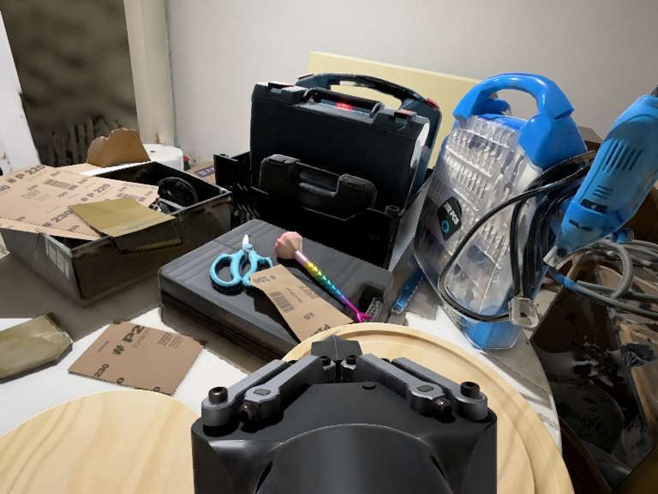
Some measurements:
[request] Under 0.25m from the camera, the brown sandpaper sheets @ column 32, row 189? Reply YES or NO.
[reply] NO.
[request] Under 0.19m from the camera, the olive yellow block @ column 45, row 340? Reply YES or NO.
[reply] NO.
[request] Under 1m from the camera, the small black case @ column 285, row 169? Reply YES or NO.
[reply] YES.
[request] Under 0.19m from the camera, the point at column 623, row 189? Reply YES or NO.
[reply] NO.
